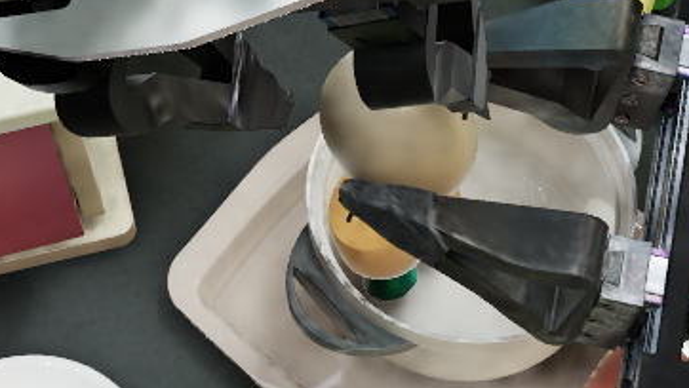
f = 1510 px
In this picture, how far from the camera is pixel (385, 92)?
35.7 cm.
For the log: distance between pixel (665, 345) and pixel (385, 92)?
11.7 cm.
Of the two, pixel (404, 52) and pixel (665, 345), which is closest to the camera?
Pixel (404, 52).
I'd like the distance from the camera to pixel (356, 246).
54.9 cm.
